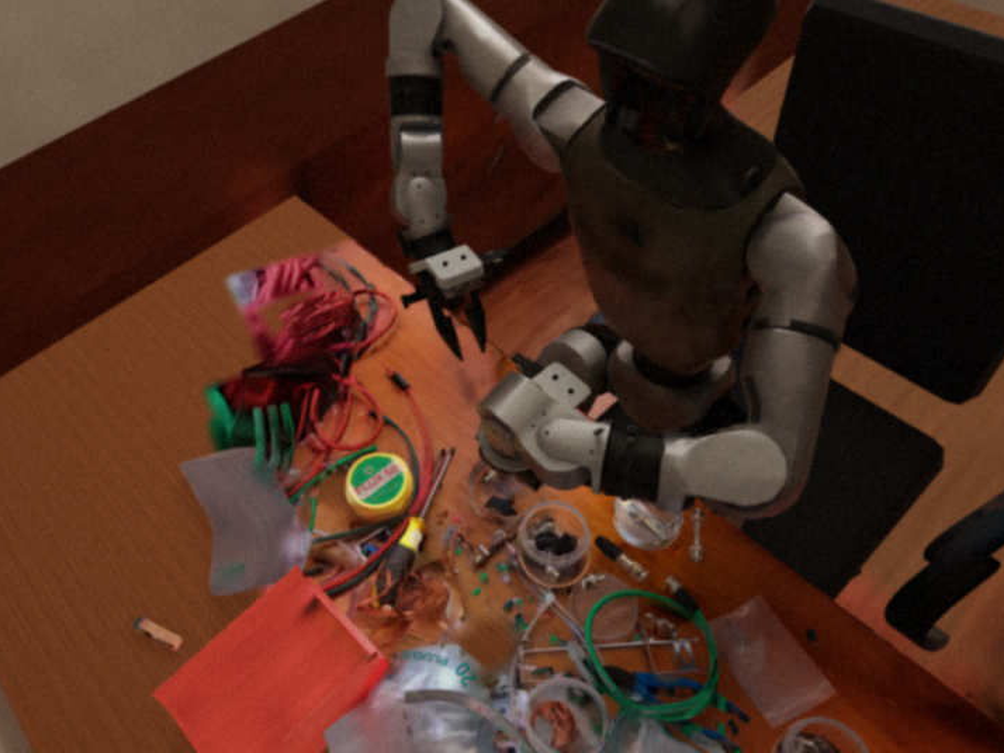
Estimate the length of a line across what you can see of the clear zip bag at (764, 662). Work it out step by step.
Real span ≈ 7.0 cm
Edges: (738, 682), (796, 640)
Span in the image = sqrt((796 - 738)^2 + (682 - 640)^2) = 72 px
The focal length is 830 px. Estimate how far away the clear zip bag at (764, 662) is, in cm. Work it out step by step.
Distance = focal length * real span / span in the image = 830 * 7.0 / 72 = 80.7 cm
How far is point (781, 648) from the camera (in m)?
0.769
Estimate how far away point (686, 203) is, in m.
0.714
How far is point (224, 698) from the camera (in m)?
0.798
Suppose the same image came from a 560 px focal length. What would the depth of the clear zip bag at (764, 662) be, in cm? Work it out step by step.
Distance = focal length * real span / span in the image = 560 * 7.0 / 72 = 54.4 cm
